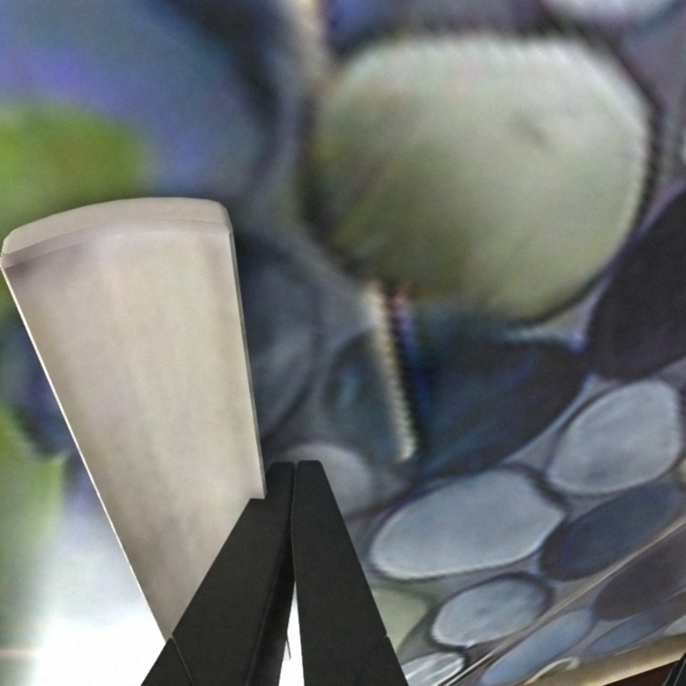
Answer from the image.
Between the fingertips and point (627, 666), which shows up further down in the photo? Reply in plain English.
In the photo, point (627, 666) appears further down.
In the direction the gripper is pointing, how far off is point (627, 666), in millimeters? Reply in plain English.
Measured along the approach axis, the fingertips are short of point (627, 666) by 31 mm.
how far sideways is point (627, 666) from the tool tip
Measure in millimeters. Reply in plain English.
The side-to-side move that centers the gripper on point (627, 666) is 117 mm right.
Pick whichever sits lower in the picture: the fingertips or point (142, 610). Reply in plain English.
In the picture, point (142, 610) appears lower than the fingertips.
